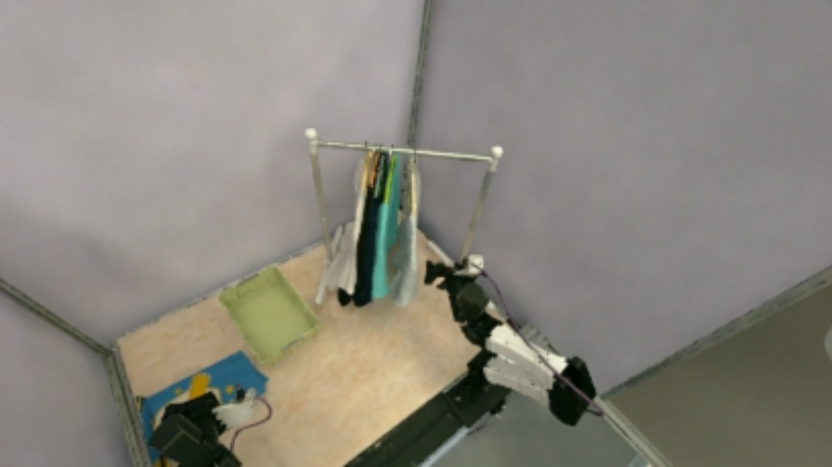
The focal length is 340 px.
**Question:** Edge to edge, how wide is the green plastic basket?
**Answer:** 22.6 centimetres

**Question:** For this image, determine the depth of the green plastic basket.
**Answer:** 116.9 centimetres

